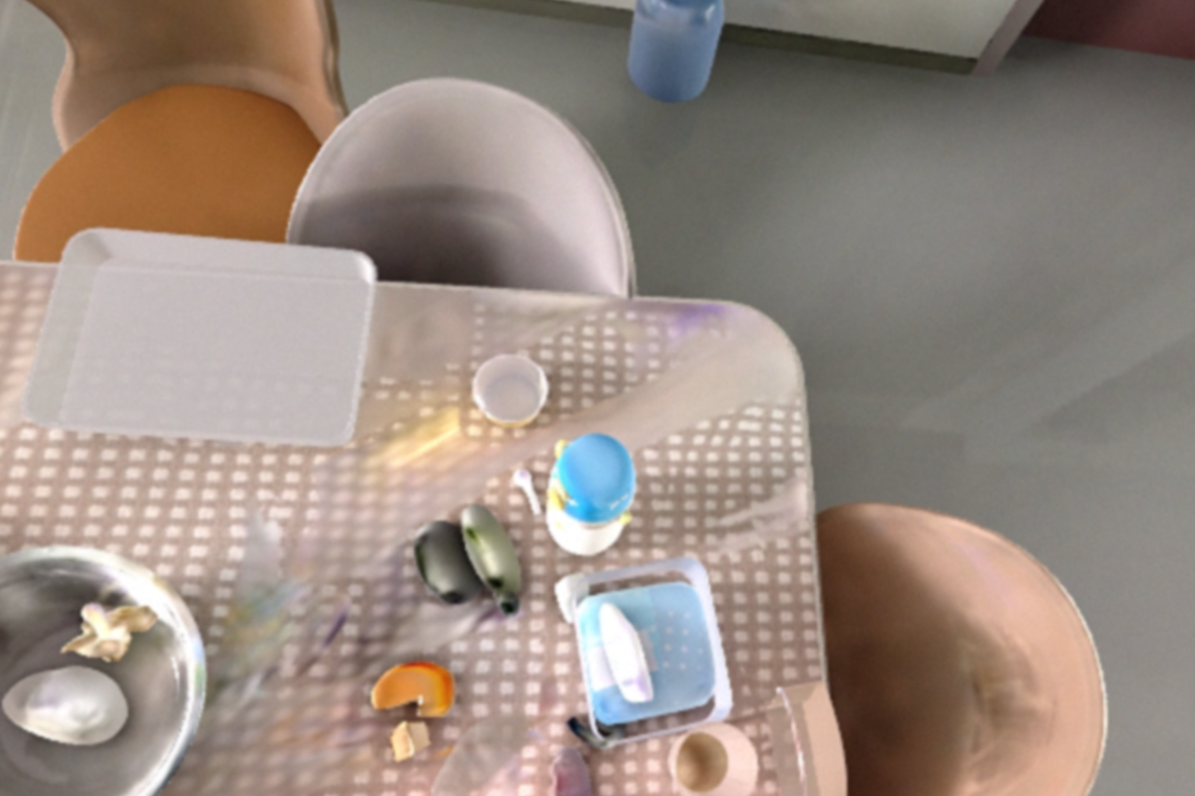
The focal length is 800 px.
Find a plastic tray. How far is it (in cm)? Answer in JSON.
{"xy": [184, 361], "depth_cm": 82.7}
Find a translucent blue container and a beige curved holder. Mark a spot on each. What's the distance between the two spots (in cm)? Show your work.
Translucent blue container: pixel (632, 651), depth ≈ 71.6 cm
Beige curved holder: pixel (801, 733), depth ≈ 72.5 cm
Gap across the image ≈ 17.0 cm
Depth gap = 72.5 - 71.6 = 0.9 cm
Total distance = sqrt(gap across the image^2 + depth gap^2) = sqrt(17.0^2 + 0.9^2) = 17.0 cm
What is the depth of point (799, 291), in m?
1.840
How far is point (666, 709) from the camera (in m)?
0.764
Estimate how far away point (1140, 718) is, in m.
1.657
